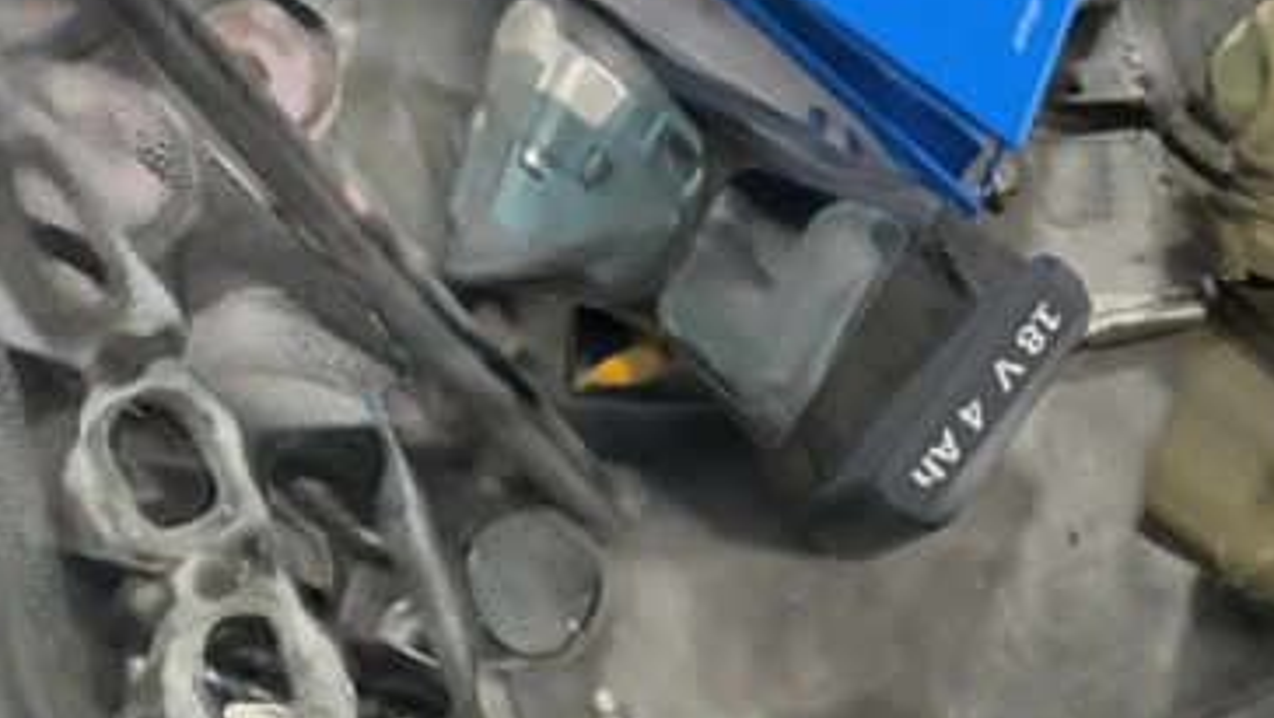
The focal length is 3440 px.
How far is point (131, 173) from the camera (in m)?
1.284
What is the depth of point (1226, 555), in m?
1.342
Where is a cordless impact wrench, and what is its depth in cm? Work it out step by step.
Location: (610, 197)
Edge pixels: (473, 111), (842, 343)
Span in the image = √((842 - 473)² + (343 - 111)²) = 436 px
True span ≈ 16.2 cm
Distance from the camera = focal length · true span / span in the image = 3440 · 16.2 / 436 = 127.8 cm
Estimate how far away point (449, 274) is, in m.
1.333
